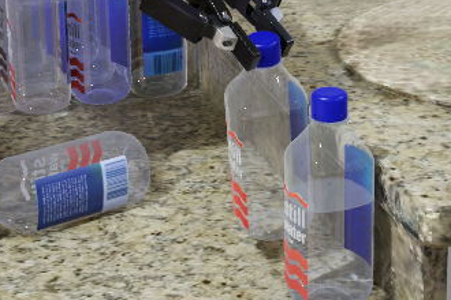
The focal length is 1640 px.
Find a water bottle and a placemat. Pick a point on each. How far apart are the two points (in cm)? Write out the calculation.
Water bottle: pixel (53, 194), depth ~ 144.9 cm
Placemat: pixel (414, 42), depth ~ 158.8 cm
Gap across the image ~ 35.1 cm
Depth gap = 158.8 - 144.9 = 13.9 cm
Straight-line distance = sqrt(gap across the image**2 + depth gap**2) = sqrt(35.1**2 + 13.9**2) = 37.8 cm
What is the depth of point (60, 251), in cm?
142.8
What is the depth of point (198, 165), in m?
1.612
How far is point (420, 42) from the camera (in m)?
1.588
